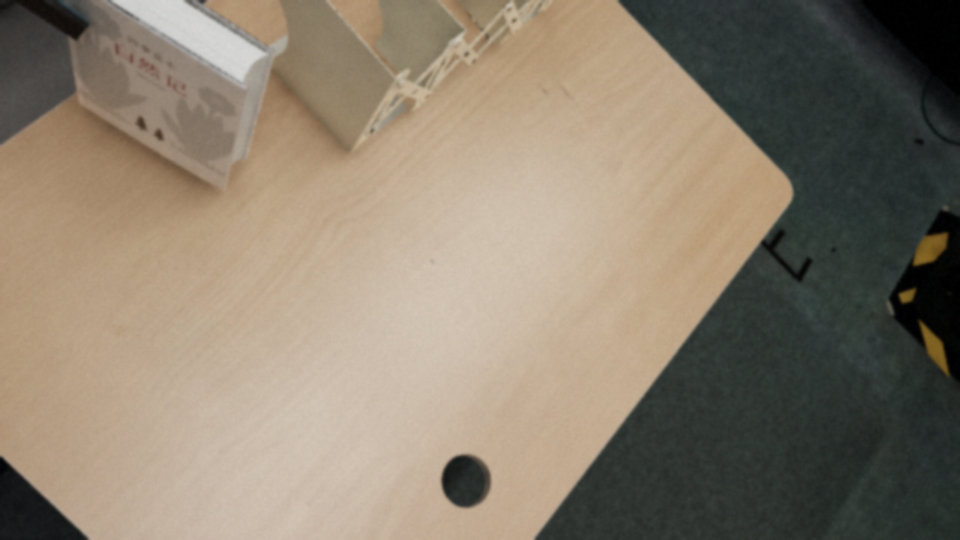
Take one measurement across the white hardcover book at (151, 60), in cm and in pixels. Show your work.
Actual span: about 15.2 cm
Edges: (88, 22), (255, 124)
Span in pixels = sqrt((255 - 88)^2 + (124 - 22)^2) = 196 px
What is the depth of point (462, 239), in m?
0.905
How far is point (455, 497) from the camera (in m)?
1.430
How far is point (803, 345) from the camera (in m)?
1.745
